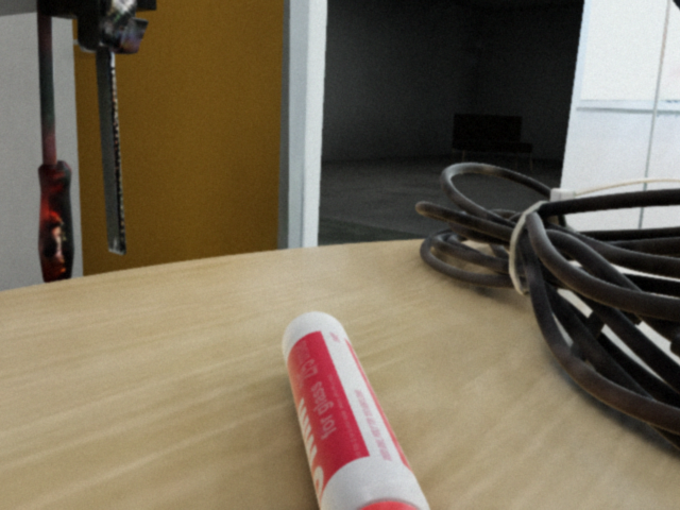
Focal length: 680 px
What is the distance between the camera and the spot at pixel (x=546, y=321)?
roughly 21.2 centimeters
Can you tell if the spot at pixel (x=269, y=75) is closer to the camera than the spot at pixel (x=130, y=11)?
no
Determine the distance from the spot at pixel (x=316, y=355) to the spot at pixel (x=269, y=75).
roughly 195.4 centimeters
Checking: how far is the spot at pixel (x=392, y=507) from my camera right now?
roughly 9.8 centimeters
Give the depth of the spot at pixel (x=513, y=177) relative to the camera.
roughly 40.6 centimeters
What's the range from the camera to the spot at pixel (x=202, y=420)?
roughly 16.1 centimeters
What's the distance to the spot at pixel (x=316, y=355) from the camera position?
roughly 15.7 centimeters
